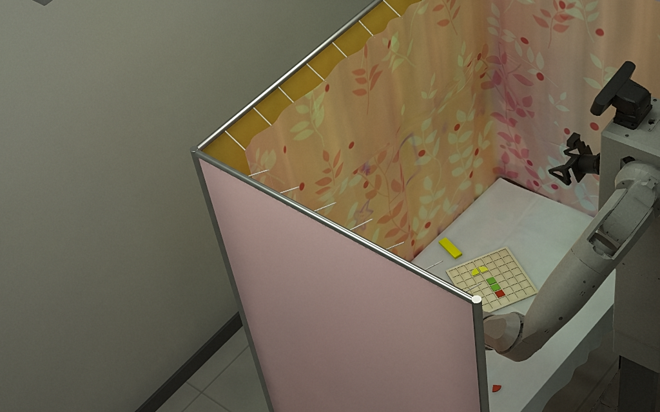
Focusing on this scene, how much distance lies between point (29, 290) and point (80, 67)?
0.74 meters

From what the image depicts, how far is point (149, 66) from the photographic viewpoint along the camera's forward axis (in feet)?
12.59

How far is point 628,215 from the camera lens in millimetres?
2904

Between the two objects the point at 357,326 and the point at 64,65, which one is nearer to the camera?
the point at 357,326

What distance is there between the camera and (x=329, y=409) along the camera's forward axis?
353.9cm

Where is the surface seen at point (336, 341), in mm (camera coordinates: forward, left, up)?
(3201, -16, -358)

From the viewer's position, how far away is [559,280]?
2988 millimetres

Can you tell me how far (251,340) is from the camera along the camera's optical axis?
3589 mm

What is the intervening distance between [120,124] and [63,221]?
0.35 metres

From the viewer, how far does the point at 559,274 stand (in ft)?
9.81

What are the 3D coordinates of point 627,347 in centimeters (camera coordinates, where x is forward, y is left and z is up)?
(355.0, -87.0, -41.4)

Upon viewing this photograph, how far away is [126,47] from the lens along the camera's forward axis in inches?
146.57

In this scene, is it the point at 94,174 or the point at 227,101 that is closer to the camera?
the point at 94,174

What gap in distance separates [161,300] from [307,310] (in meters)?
1.31

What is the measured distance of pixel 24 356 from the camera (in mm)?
3935

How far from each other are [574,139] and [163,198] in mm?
1421

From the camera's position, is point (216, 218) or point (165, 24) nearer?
point (216, 218)
